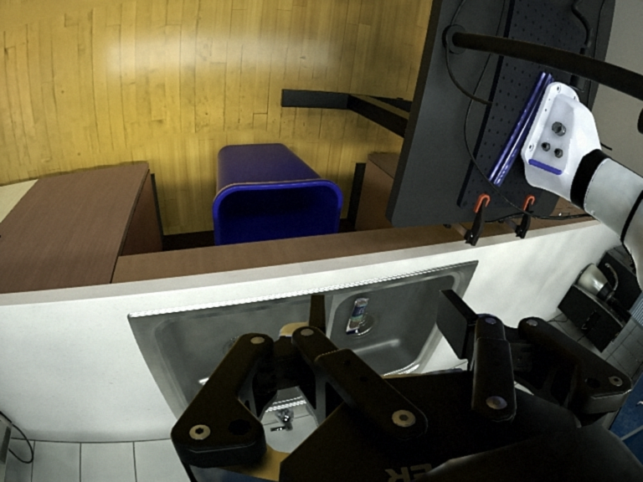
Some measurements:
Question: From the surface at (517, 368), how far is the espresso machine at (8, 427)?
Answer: 1216 millimeters.

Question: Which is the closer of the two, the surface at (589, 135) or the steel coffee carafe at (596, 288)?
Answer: The surface at (589, 135).

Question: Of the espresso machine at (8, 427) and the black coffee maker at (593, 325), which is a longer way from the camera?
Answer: The black coffee maker.

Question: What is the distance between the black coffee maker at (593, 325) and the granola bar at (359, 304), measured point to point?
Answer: 1273 millimeters.

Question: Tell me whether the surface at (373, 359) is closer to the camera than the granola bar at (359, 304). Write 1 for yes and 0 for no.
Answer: 0

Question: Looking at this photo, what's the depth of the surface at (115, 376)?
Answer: 580 millimeters.

